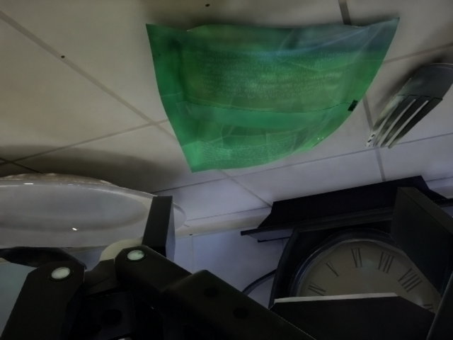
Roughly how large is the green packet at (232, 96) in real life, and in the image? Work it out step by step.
Physical size ~ 9.0 cm
Edge pixels: (160, 98), (365, 93)
Size in pixels = sqrt((365 - 160)**2 + (98 - 93)**2) = 205 px
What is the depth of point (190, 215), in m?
0.444
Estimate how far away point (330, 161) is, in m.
0.314
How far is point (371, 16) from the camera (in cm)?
16.2
